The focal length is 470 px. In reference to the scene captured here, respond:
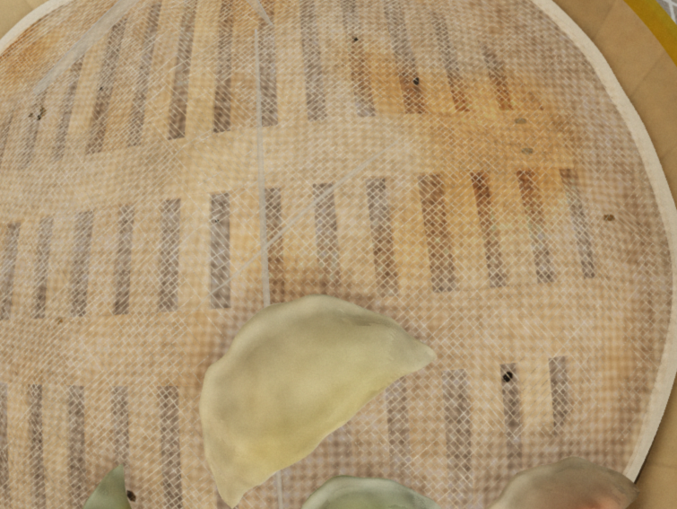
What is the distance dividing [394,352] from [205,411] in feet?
0.136

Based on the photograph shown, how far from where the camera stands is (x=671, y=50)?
95 millimetres

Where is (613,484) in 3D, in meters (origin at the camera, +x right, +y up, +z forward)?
(0.062, -0.050, 0.084)

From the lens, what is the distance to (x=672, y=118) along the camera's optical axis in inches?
4.07

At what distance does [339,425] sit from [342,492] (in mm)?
16

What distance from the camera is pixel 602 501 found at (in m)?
0.079

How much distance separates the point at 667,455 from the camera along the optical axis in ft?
0.286

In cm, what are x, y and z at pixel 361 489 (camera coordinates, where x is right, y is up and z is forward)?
(0.5, -4.8, 8.8)

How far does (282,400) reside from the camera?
3.23 inches

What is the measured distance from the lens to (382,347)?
92 mm

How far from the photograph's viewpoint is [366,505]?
3.33 inches

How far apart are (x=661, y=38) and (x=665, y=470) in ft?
0.352

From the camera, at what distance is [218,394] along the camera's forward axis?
91mm

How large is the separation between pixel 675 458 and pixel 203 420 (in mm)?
110
